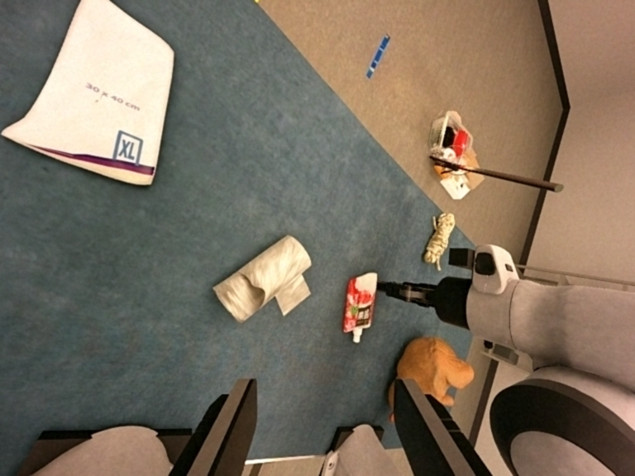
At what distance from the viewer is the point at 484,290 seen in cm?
28.0

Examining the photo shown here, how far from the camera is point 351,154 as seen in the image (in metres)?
0.461

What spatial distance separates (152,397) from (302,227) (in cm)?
34.2

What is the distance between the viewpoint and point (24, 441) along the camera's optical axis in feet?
0.822

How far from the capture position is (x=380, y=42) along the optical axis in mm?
1428

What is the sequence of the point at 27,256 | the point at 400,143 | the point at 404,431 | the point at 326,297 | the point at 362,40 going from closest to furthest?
the point at 404,431 < the point at 27,256 < the point at 326,297 < the point at 362,40 < the point at 400,143

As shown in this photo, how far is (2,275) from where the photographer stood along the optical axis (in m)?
0.231

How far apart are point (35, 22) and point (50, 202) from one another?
18.7 cm

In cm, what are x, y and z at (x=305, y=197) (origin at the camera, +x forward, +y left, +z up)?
(41.2, 2.3, 7.8)

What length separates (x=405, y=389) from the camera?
80mm

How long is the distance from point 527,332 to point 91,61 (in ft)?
1.868

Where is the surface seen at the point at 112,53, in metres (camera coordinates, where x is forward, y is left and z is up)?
(0.247, 0.234, 0.211)

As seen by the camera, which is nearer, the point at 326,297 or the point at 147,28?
the point at 147,28

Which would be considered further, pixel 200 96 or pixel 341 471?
pixel 341 471

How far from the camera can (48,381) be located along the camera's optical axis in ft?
0.840

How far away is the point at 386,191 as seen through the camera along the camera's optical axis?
1.726 feet

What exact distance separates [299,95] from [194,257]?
12.92 inches
